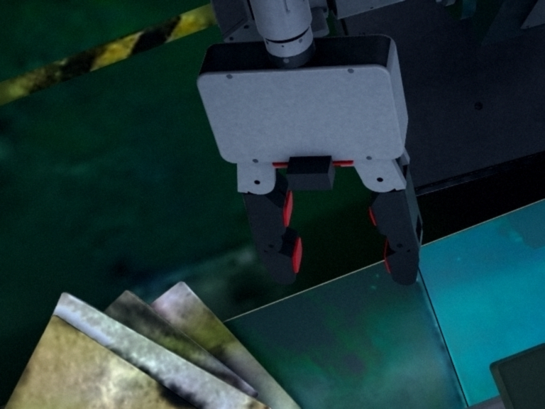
Which is nearer to us in this shot, point (478, 137) or point (103, 263)?
Point (478, 137).
Please tell me whether point (6, 390) or point (379, 312) is farther from the camera.
Point (6, 390).
Estimate how far from the lens point (95, 326) is. [meters]
Approximately 1.40 m.
Distance from camera: which is greater, point (475, 191) or point (408, 264)?
Point (475, 191).
I'm wondering how far point (95, 326) is from point (103, 263). [meters]
Approximately 0.82 m.
